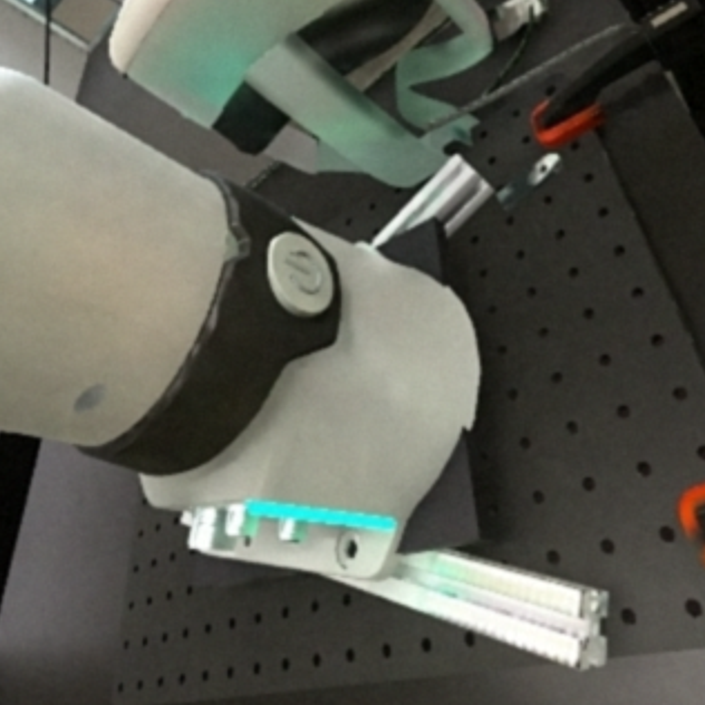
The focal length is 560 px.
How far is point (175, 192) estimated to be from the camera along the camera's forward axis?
0.604ft

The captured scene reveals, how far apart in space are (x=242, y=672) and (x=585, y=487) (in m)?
0.24

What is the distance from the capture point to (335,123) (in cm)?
31.6

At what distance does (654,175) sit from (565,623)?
0.22 m

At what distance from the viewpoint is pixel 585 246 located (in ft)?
0.94

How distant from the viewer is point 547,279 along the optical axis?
0.977ft

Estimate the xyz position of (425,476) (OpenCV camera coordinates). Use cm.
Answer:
(3.5, 5.2, 26.8)

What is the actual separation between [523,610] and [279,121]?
276 millimetres

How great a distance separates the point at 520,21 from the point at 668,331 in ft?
0.86

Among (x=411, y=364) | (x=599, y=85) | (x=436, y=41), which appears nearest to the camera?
(x=411, y=364)

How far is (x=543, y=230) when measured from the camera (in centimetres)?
30.7

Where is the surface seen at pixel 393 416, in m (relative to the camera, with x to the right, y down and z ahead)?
(0.019, 0.023, 0.249)

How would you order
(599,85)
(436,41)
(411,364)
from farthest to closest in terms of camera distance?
(436,41) → (599,85) → (411,364)

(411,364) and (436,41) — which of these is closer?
(411,364)

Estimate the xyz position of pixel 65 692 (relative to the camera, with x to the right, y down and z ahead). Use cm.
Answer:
(-23.6, 27.2, 54.3)

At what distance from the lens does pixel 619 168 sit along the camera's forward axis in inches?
11.72

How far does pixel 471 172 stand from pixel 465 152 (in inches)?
2.10

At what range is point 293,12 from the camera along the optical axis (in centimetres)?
25.8

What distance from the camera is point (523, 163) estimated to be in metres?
0.33

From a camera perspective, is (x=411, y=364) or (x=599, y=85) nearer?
(x=411, y=364)

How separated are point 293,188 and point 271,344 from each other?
14.46 inches

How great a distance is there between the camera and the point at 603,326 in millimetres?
270
